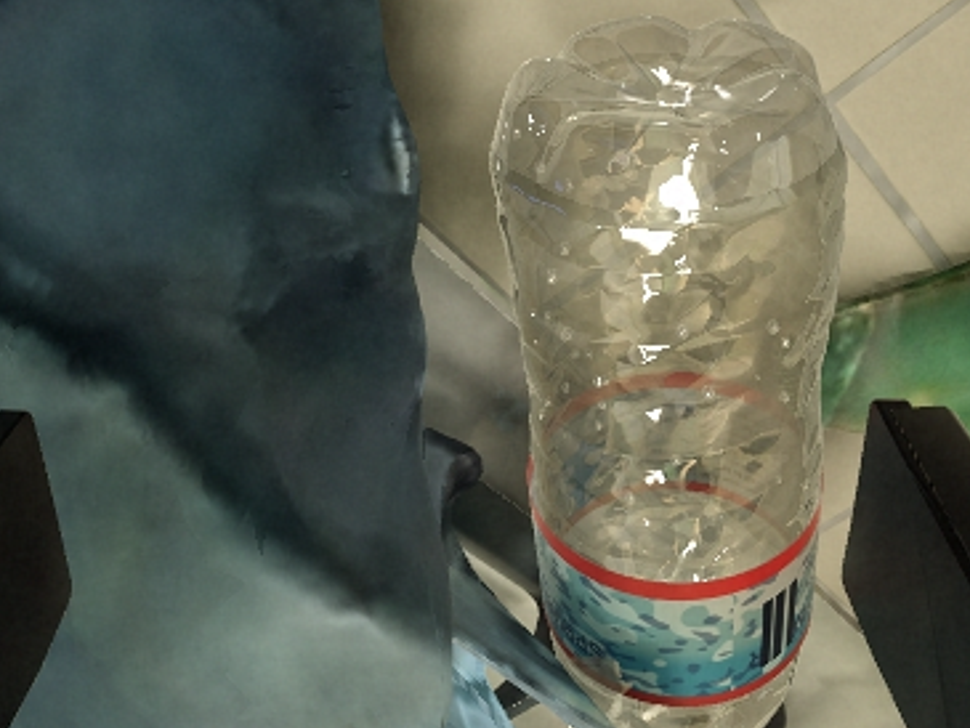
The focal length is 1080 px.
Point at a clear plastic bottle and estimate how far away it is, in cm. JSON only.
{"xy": [686, 333], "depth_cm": 17.2}
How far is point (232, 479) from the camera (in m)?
0.168
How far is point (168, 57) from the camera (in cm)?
16.8
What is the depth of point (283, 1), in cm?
17.7
